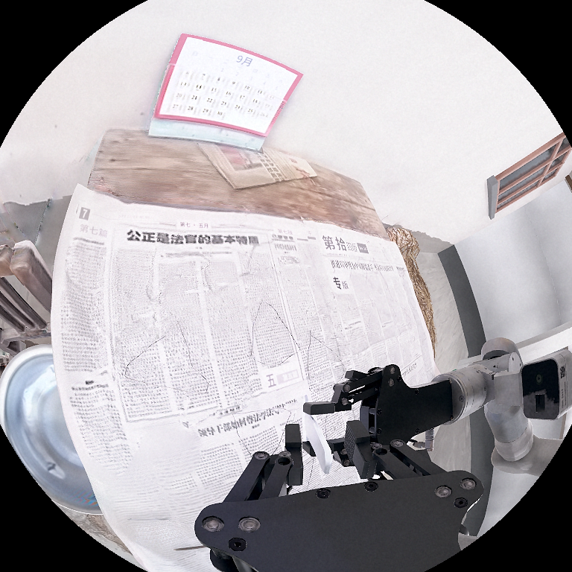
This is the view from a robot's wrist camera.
Measured from the camera, the white utensil near (326, 456) is 7.4 cm away.
Measured from the camera, the pale folded newspaper near (263, 167) is 41.2 cm away.
Measured from the camera, point (159, 454) is 15.6 cm away.
Measured from the camera, point (322, 304) is 35.8 cm away.
Measured from the camera, point (268, 96) is 31.4 cm away.
Measured from the camera, point (234, 308) is 27.1 cm away.
Measured from the camera, point (408, 425) is 13.4 cm away.
A straight line from point (408, 425) to point (158, 234) would be 34.3 cm long.
